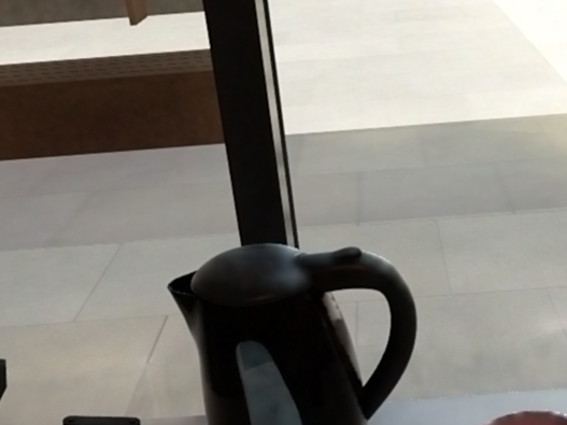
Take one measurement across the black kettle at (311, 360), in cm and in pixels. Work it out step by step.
Physical span ≈ 20.4 cm
Opposite edges: (201, 390), (416, 332)
Span in the image = √((416 - 201)² + (390 - 332)²) = 223 px
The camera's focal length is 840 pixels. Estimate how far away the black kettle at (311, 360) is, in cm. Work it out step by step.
Depth = focal length × physical span / span in the image = 840 × 20.4 / 223 = 76.8 cm
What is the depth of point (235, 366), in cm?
73.1
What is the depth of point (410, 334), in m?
0.787
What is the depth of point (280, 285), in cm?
73.0
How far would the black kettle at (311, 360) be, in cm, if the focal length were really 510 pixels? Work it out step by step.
Depth = focal length × physical span / span in the image = 510 × 20.4 / 223 = 46.7 cm
